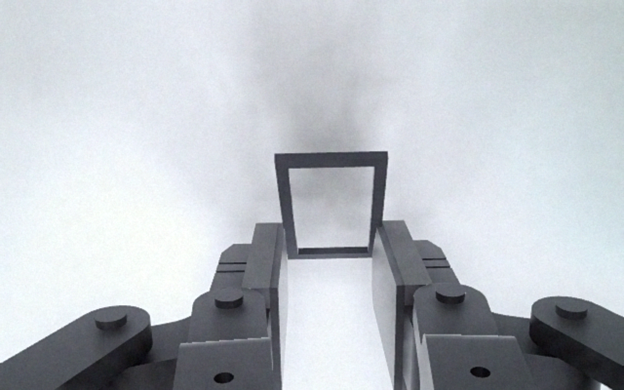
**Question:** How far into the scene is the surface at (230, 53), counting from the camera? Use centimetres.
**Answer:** around 16.6 cm

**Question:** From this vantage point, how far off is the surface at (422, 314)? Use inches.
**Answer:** around 4.2 in

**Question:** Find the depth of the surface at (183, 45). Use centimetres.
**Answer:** around 16.5 cm

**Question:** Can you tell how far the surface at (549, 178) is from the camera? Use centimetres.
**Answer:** around 17.3 cm

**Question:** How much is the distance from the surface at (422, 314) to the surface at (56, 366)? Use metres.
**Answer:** around 0.055 m

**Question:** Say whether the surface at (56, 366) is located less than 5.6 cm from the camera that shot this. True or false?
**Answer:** false

